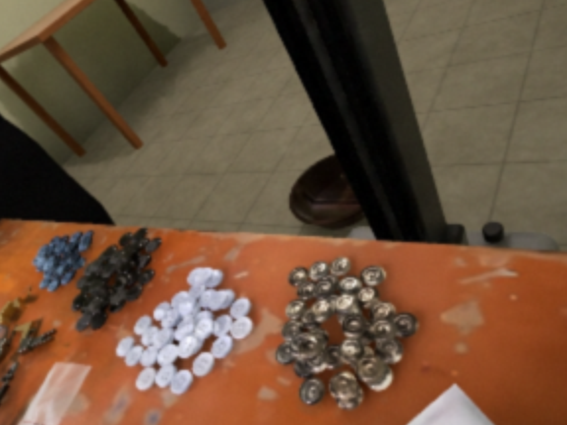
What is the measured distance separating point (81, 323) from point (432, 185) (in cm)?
61.4

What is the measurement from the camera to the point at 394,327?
196mm

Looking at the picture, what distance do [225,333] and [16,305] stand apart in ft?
0.82

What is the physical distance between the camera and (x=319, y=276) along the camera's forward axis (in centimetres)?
24.3

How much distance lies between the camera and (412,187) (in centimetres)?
65.7

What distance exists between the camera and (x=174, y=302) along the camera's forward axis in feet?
0.94

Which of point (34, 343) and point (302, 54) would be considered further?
point (302, 54)

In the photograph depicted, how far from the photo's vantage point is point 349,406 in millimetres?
182

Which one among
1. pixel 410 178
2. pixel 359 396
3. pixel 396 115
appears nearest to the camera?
pixel 359 396

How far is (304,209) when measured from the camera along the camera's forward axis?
1477 millimetres

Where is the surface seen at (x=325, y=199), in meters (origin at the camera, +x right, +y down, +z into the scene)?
(0.153, -0.042, 1.515)

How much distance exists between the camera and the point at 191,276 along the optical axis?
0.980 ft

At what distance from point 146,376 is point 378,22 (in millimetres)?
495

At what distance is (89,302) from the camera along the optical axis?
32.9cm

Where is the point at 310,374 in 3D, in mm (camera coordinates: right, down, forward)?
(13, 82, 202)

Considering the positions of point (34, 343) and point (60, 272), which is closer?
point (34, 343)

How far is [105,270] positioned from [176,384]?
0.506ft
